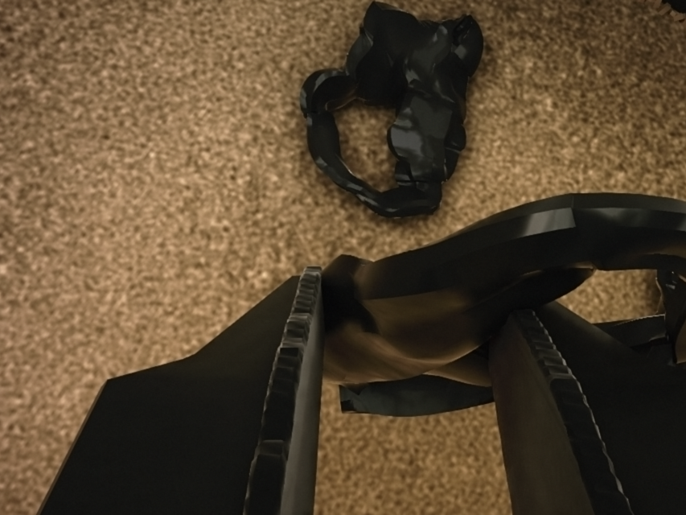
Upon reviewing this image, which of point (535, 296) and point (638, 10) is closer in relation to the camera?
point (535, 296)

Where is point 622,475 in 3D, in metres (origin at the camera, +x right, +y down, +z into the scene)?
(0.017, 0.013, 0.053)

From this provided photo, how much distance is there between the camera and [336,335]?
9.7 centimetres

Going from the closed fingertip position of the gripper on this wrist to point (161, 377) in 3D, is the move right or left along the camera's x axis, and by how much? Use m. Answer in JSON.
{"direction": "left", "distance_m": 0.020}

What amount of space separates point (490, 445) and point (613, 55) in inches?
5.85

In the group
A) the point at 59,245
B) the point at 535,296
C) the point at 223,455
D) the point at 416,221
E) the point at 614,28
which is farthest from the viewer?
the point at 614,28

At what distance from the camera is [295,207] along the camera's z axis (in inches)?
11.11

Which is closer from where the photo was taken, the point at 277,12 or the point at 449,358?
the point at 449,358

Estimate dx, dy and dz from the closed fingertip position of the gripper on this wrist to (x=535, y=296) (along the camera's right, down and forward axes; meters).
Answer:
(0.010, -0.001, -0.022)

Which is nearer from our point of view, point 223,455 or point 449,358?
point 223,455

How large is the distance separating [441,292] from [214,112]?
0.224 metres

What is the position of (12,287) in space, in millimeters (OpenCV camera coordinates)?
(-95, 9, 260)

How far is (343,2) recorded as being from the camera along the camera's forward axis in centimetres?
30.6

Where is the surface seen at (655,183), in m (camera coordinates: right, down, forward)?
(0.109, -0.026, 0.309)

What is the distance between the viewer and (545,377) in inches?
2.48

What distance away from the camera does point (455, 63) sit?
29.2cm

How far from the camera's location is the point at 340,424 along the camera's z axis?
0.266m

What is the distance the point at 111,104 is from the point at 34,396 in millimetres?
92

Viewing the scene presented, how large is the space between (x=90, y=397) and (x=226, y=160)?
8.3 cm

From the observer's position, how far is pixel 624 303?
29.4 cm

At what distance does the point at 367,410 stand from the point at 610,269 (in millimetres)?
57

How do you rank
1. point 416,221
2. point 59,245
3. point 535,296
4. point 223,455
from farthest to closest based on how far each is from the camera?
point 416,221
point 59,245
point 535,296
point 223,455

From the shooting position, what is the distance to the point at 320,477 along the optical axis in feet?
0.855

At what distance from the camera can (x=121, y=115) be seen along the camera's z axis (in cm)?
28.0

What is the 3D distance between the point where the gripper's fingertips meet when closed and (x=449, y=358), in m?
0.013

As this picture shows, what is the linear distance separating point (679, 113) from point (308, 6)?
0.138 meters

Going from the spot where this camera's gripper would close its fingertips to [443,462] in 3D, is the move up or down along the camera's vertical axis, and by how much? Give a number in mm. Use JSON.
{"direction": "down", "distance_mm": 57}
